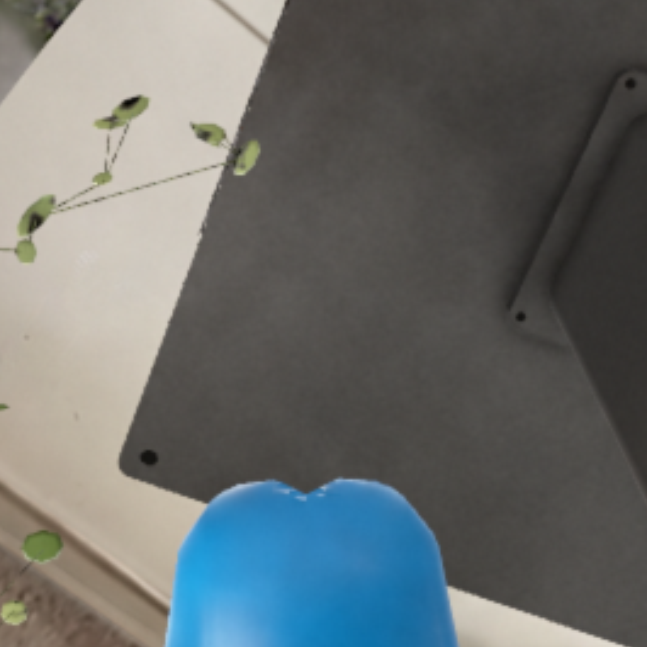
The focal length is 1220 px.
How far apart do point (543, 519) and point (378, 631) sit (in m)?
0.78

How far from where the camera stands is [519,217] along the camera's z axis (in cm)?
76.1

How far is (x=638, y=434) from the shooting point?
22.24 inches

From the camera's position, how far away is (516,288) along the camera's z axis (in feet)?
2.54

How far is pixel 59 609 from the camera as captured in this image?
1.10 metres

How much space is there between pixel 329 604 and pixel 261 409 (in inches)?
28.78

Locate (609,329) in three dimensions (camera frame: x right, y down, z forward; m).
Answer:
(0.150, 0.003, 0.644)

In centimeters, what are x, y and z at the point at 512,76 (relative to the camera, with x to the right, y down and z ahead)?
(11.3, -14.9, 72.8)

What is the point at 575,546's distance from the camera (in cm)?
84.8

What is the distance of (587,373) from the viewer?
2.153ft

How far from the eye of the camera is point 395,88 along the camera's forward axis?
2.397ft

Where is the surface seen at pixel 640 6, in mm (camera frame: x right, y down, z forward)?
(187, -188, 712)

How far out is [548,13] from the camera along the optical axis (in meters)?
0.71

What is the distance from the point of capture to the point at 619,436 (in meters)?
0.59
